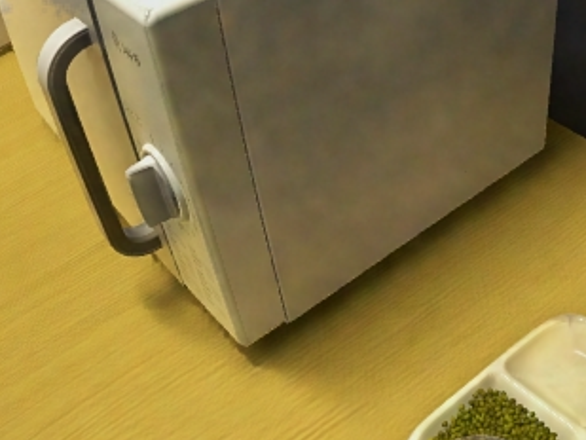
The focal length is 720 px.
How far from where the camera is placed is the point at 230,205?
0.396m

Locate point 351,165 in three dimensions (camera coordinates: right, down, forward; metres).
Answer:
(0.035, -0.033, 0.438)

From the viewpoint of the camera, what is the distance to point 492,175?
21.29 inches

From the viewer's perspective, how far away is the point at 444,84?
0.452m

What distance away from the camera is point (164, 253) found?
514 mm

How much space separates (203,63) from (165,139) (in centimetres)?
5.0

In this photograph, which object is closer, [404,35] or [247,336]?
[404,35]

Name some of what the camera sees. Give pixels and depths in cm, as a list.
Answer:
- white divided dish [547, 365]: 43.4 cm
- white microwave oven [325, 33]: 37.3 cm

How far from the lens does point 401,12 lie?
1.303 feet

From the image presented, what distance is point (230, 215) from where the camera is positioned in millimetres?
400

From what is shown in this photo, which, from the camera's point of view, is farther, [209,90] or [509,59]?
[509,59]

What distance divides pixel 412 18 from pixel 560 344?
8.93 inches

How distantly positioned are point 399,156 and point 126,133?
17.3 centimetres

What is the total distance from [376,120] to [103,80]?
0.166 m

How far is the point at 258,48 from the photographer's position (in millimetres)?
353

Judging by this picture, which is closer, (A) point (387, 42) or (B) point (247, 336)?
(A) point (387, 42)

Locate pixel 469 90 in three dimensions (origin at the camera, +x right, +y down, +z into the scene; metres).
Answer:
(0.117, -0.088, 0.471)

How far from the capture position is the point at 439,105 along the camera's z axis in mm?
460
